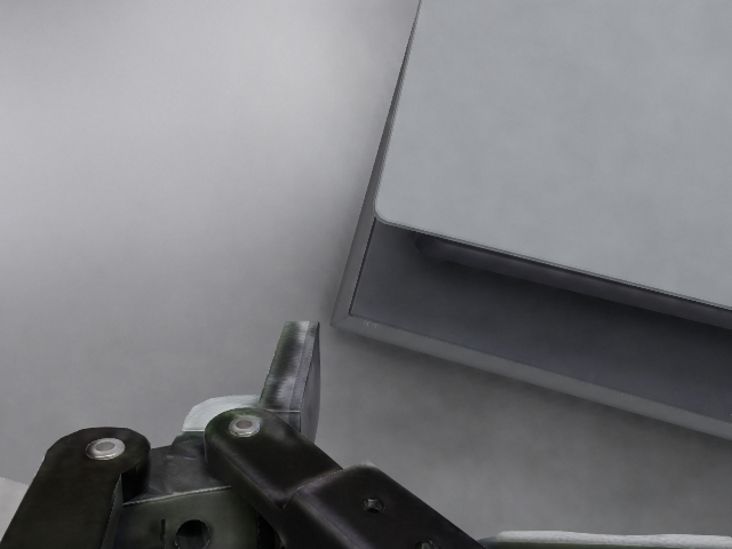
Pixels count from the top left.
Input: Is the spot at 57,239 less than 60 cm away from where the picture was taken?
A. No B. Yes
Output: B.
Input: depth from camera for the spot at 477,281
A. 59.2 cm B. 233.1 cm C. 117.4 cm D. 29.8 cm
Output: D.
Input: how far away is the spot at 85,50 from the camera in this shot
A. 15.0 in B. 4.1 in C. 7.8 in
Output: A.
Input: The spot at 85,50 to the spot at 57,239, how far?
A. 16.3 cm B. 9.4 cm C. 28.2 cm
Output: B.
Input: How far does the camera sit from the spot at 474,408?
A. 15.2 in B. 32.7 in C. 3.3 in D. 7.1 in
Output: A.
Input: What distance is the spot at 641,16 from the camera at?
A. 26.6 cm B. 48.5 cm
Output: A.
